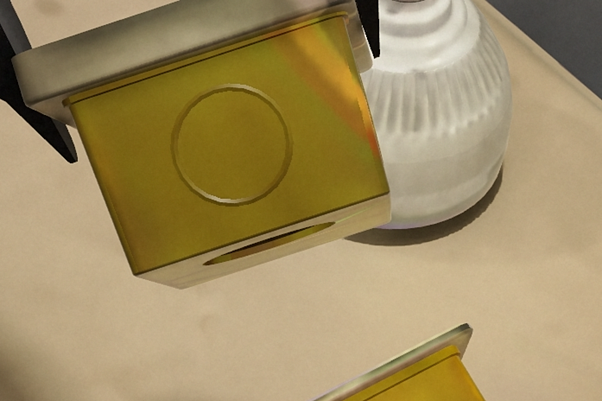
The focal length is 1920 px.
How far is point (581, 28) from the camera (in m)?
0.792
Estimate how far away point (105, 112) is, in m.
0.408
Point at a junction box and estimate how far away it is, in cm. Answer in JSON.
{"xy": [167, 123], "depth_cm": 40.8}
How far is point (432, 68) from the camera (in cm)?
65.1
